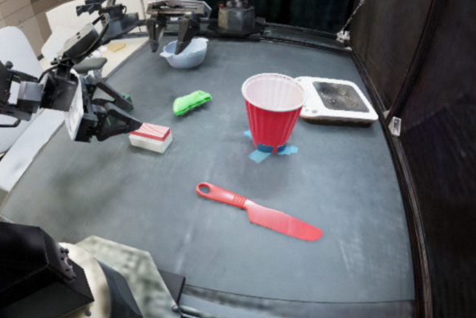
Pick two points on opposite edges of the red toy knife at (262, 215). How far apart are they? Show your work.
Physical span: about 19.3 cm
Edge pixels: (196, 188), (319, 238)
Span in pixels = sqrt((319 - 196)^2 + (238 - 188)^2) = 133 px
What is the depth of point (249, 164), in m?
0.404
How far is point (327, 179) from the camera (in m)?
0.379
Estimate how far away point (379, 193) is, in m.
0.357
